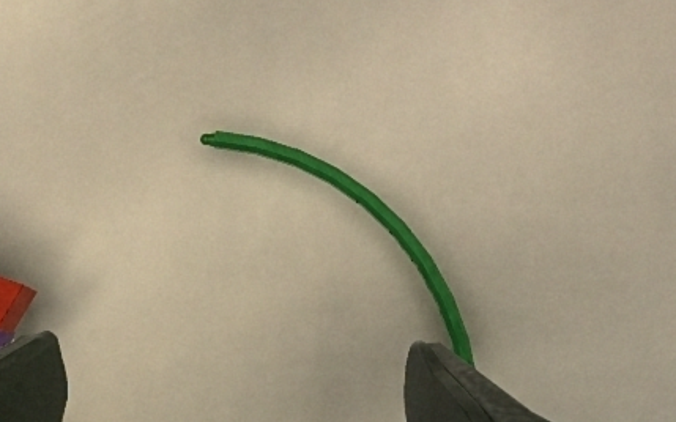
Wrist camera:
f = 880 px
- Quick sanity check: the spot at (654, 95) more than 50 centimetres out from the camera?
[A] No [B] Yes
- [A]
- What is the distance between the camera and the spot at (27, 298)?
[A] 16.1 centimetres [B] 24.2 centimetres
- [B]
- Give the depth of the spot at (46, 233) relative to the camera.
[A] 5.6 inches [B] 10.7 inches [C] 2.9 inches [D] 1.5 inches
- [B]
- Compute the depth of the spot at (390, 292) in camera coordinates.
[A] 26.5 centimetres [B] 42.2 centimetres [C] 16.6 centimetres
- [A]
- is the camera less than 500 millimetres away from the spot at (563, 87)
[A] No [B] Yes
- [B]
